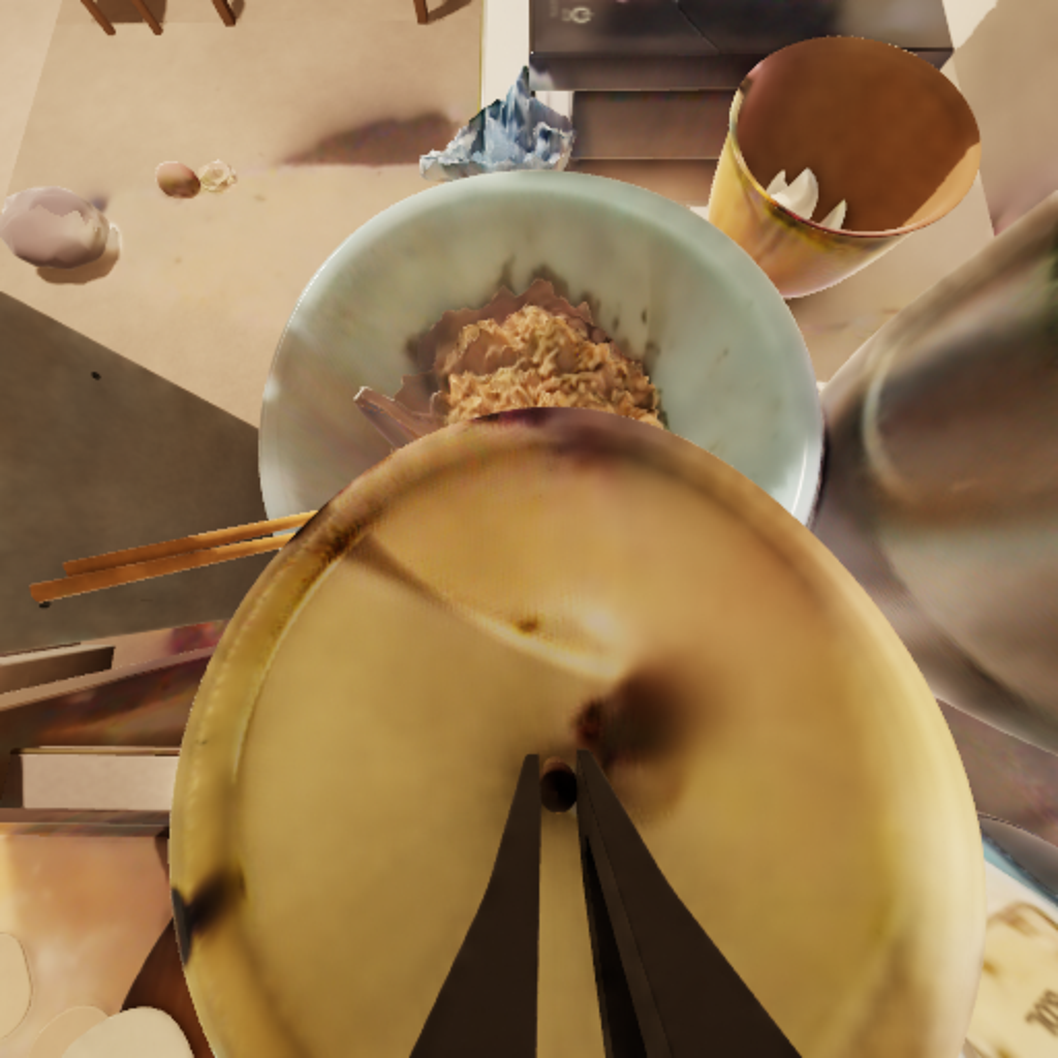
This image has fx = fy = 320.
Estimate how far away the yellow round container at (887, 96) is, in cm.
28.1
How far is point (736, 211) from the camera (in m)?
0.281
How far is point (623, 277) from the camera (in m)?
0.256
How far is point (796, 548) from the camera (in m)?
0.096
